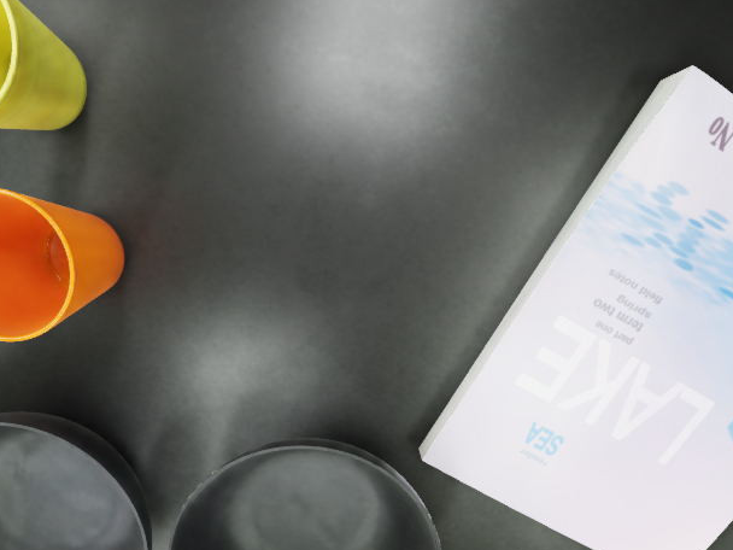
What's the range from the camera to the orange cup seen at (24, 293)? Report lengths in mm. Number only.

269

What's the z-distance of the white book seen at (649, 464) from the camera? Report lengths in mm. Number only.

326

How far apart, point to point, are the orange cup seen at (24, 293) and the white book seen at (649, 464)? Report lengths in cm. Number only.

42

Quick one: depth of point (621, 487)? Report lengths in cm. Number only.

33

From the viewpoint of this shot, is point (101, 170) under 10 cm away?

No

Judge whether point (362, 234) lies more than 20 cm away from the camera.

Yes

